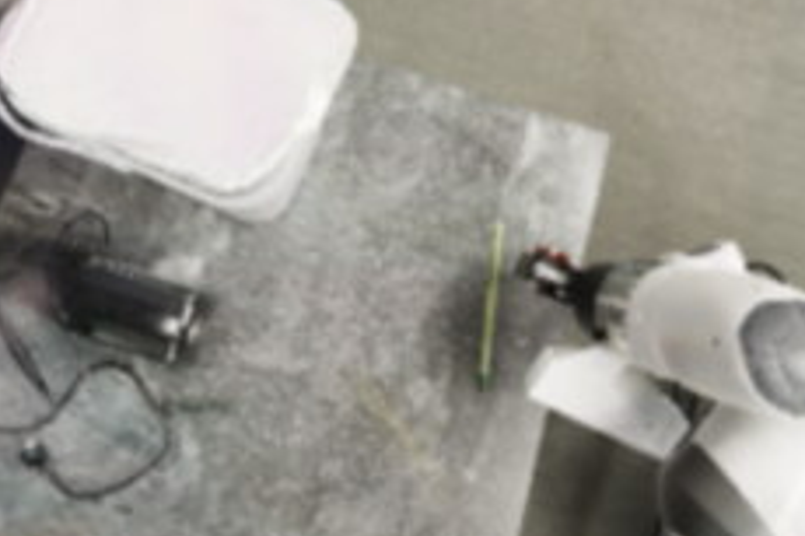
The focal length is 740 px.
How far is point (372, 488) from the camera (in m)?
0.749
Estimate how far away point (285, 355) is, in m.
0.776
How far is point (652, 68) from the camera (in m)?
1.811
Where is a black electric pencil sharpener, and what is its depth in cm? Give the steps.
Pixel: (138, 310)
Opposite edges: (74, 289), (206, 333)
Size in the image = sqrt((206 - 74)^2 + (333 - 289)^2) = 139 px
True size ≈ 12.8 cm
Distance = focal length * true size / size in the image = 740 * 12.8 / 139 = 68.1 cm
